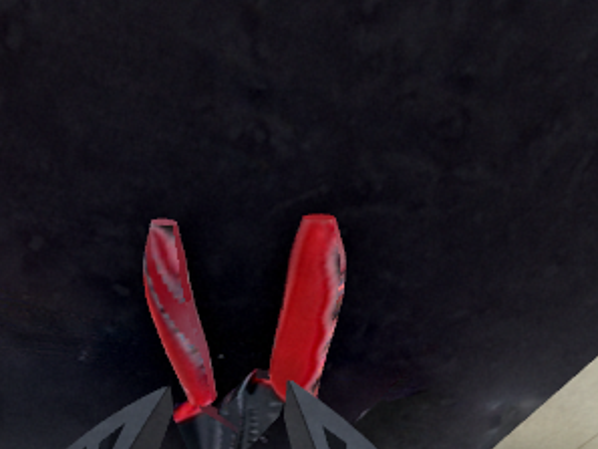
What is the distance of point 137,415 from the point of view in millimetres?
74

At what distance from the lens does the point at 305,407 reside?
0.08 metres

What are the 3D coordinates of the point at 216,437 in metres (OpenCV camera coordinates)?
(-0.036, 0.093, 0.125)

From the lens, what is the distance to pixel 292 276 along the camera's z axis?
108mm

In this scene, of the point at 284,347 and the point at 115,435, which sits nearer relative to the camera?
the point at 115,435

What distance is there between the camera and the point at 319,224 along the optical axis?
0.339ft

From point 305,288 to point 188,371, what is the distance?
2.15 inches

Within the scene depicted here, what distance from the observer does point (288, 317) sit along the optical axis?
113 millimetres

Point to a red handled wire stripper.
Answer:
(162, 262)

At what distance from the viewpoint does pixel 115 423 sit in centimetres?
7.1

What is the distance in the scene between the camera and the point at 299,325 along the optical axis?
0.369 ft

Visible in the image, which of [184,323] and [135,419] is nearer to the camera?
[135,419]

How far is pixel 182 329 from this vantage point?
105 millimetres

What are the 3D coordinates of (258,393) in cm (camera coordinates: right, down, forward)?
(-1.8, 7.1, 12.5)

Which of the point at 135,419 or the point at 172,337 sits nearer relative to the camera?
the point at 135,419

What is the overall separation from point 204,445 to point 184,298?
74 millimetres

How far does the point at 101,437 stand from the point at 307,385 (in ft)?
0.25

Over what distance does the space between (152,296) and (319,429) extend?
64 mm
